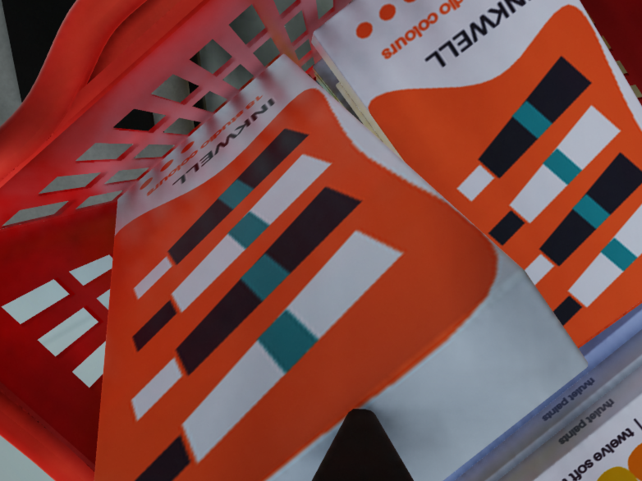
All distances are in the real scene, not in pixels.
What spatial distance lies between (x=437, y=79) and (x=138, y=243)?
15.5 centimetres

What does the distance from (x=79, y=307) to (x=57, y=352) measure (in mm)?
815

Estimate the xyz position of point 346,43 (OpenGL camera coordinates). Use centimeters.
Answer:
(1.2, 9.1, -26.7)

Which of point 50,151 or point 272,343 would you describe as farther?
point 50,151

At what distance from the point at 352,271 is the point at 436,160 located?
0.16 meters

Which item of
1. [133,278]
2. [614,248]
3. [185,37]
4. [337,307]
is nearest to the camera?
[337,307]

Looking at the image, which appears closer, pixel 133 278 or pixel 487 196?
pixel 133 278

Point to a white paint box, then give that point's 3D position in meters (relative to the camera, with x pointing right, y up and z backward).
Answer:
(545, 421), at (0.148, -0.119, -0.373)

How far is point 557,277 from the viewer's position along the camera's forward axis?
29.6 cm

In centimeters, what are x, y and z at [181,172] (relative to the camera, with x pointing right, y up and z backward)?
(-6.2, 3.0, -26.0)

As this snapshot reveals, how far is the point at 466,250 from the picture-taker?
0.12 metres

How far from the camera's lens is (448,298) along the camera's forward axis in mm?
110

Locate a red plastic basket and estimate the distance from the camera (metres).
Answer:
[122,69], 0.171 metres

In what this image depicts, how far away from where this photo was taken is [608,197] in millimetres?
288

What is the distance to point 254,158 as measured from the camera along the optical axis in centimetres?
21.8

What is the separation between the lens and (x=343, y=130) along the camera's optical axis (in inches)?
7.33

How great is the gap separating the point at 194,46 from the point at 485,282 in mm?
132

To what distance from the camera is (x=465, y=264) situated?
0.11 meters

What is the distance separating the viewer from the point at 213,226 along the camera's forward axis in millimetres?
201
